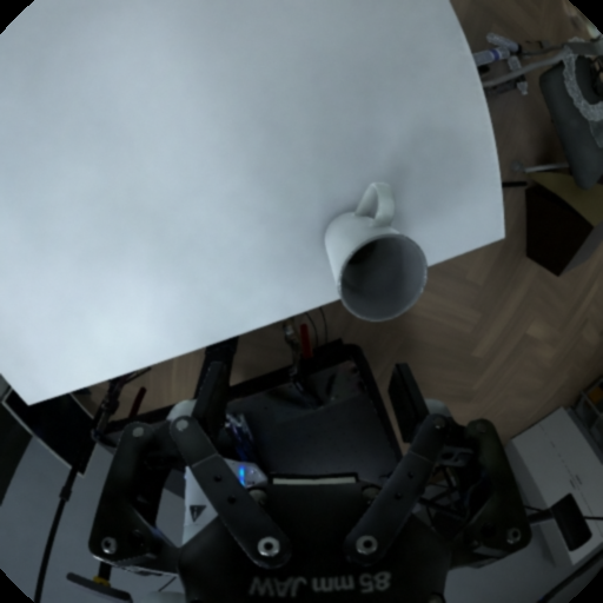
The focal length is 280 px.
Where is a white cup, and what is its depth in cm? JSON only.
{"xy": [396, 279], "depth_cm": 28.0}
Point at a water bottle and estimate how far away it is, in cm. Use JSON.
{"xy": [482, 58], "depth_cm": 64.8}
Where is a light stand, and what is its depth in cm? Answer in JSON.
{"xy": [66, 492], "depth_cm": 45.4}
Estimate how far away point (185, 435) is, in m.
0.089
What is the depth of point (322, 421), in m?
0.468
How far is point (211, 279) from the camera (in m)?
0.357
